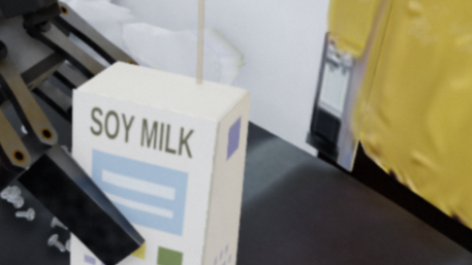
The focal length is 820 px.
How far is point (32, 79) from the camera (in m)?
0.363
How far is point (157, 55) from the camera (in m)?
0.631
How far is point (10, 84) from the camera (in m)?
0.346
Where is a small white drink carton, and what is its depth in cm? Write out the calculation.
Position in the image: (139, 145)
Edges: (72, 146), (244, 161)
Size in pixels = sqrt((244 - 72)**2 + (161 - 146)**2) = 173 px
Actual size ~ 7.5 cm
Depth = focal length * actual size / size in pixels = 820 * 7.5 / 173 = 35.5 cm
